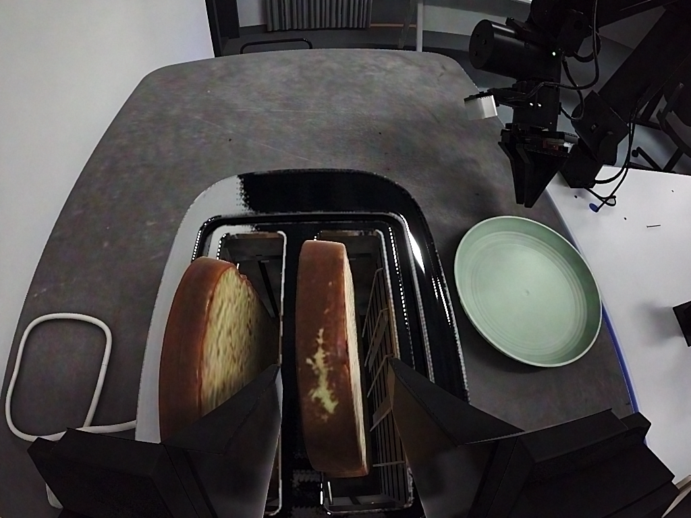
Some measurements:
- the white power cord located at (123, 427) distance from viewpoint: 250 millimeters
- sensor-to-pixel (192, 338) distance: 111 millimeters
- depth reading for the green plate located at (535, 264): 396 millimeters
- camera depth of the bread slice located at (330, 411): 106 millimeters
